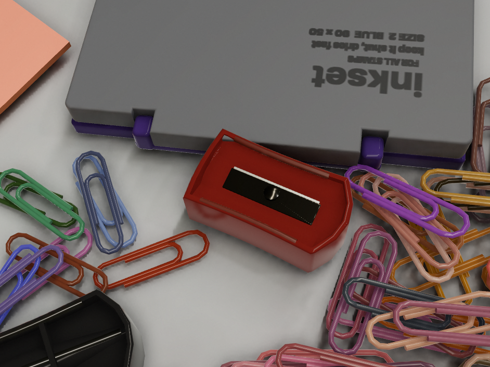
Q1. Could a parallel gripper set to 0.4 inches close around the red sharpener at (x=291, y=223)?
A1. No.

